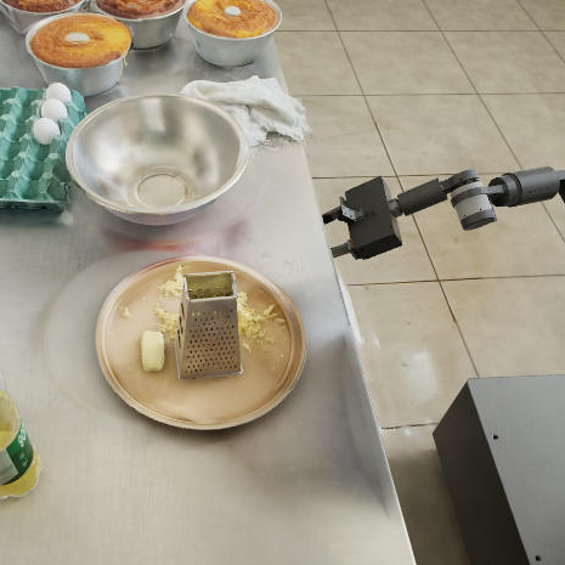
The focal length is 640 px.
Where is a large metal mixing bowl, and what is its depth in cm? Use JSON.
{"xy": [119, 157], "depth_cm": 108.6}
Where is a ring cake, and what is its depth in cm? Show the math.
Location: (250, 16)
Edge pixels: (188, 19), (277, 19)
Apparent size = 277 - 188 = 89 px
Actual size ≈ 17.7 cm
Depth = focal length · actual size / apparent size = 640 · 17.7 / 89 = 127.3 cm
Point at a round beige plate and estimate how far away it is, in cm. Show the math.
Location: (134, 385)
Edge pixels: (95, 343), (306, 343)
Apparent size = 306 - 95 = 211 px
Actual size ≈ 28.2 cm
Depth = focal length · actual size / apparent size = 640 · 28.2 / 211 = 85.5 cm
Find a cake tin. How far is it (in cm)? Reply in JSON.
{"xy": [256, 45], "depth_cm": 126.5}
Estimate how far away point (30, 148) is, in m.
1.075
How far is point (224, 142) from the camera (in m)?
1.069
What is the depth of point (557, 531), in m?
1.260
